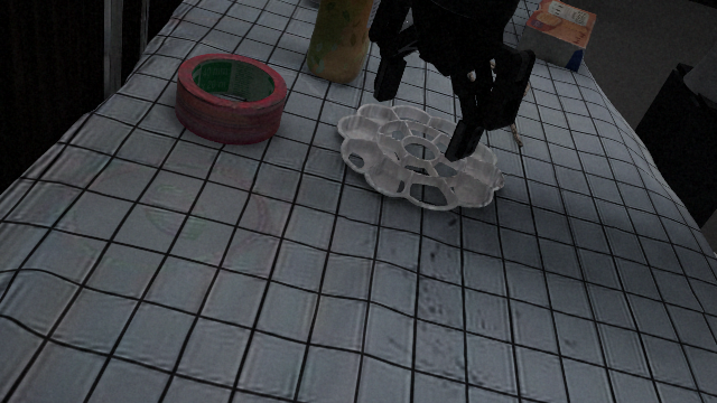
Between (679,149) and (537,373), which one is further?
(679,149)

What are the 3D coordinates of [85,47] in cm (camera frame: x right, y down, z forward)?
(-36.3, -20.5, 82.0)

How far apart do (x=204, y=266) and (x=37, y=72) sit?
17.57 inches

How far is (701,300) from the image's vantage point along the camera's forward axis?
577 mm

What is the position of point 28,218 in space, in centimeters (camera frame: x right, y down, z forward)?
(-24.0, 1.3, 44.8)

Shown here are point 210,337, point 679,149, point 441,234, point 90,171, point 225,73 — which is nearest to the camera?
point 210,337

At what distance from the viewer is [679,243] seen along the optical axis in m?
0.64

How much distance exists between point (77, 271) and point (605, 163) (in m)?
0.59

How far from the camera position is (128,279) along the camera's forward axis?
0.43 meters

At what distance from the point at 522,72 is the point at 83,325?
33.8 cm

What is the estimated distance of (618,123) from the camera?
2.784 feet

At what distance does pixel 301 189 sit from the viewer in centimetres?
55.4

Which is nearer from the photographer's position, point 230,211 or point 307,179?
point 230,211

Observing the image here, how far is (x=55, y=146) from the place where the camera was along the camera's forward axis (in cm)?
51.5

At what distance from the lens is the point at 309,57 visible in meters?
0.71

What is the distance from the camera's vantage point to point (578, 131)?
789 mm

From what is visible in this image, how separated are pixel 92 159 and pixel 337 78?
0.987 ft
